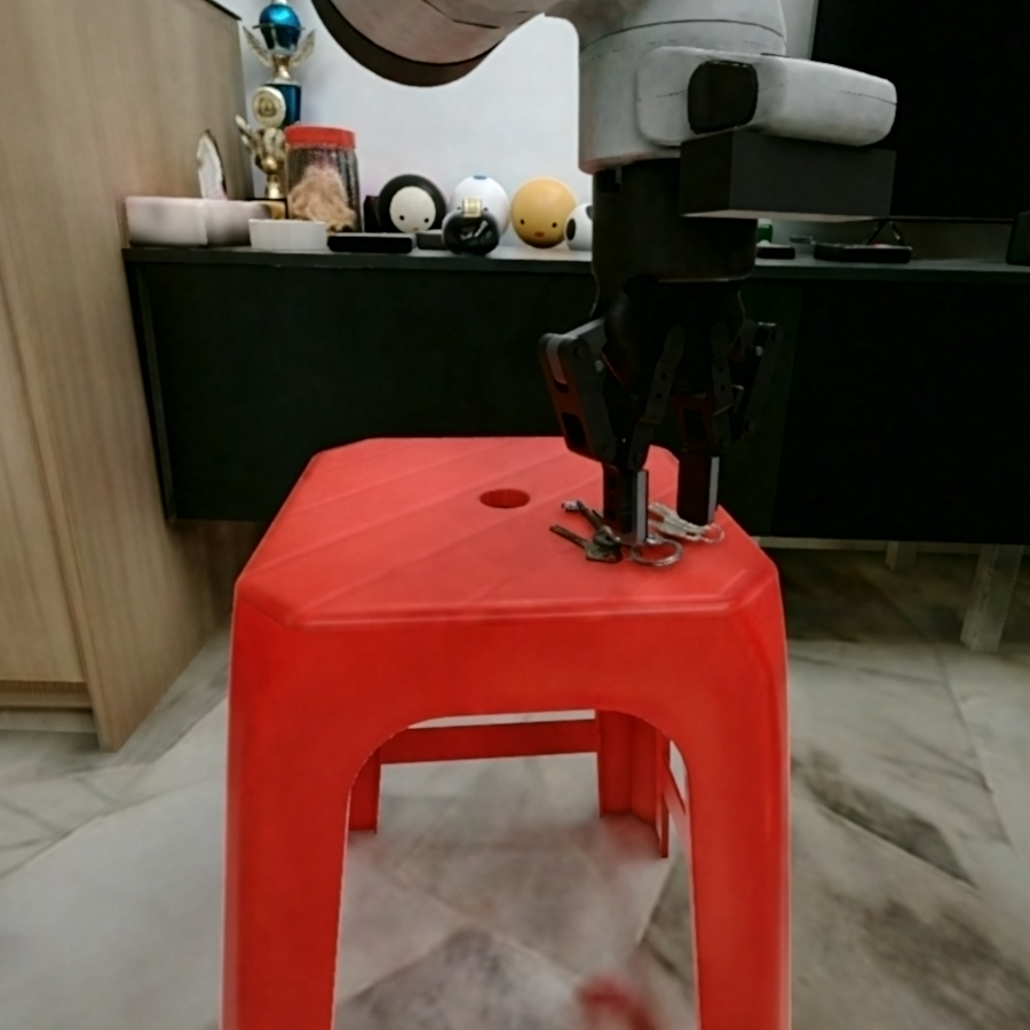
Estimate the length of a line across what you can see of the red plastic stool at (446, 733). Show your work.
Physical span ≈ 27.0 cm
Endpoints: (226, 733), (789, 733)
Span in the image = 789 − 226 = 563 px
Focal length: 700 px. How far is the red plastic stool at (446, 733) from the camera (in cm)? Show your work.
Distance = focal length × physical span ÷ span in the image = 700 × 27.0 ÷ 563 = 33.6 cm
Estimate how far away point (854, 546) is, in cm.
140.9
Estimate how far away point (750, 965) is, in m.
0.374
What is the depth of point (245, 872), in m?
0.334
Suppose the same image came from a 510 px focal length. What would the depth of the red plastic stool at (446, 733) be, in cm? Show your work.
Distance = focal length × physical span ÷ span in the image = 510 × 27.0 ÷ 563 = 24.5 cm
